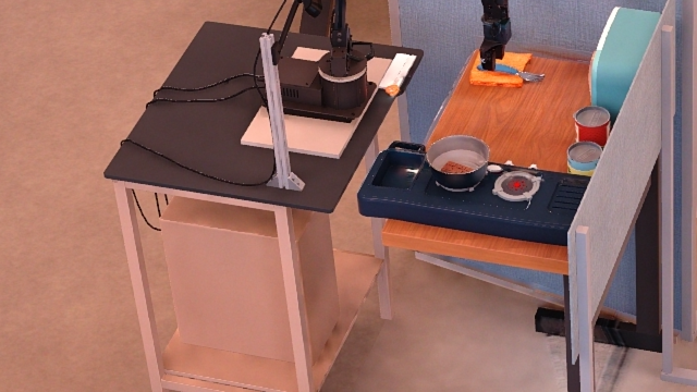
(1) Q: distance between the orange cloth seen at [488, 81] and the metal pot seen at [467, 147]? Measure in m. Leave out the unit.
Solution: 0.30
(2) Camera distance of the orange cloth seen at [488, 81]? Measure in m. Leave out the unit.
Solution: 4.70
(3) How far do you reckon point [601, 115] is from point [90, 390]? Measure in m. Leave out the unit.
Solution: 1.37
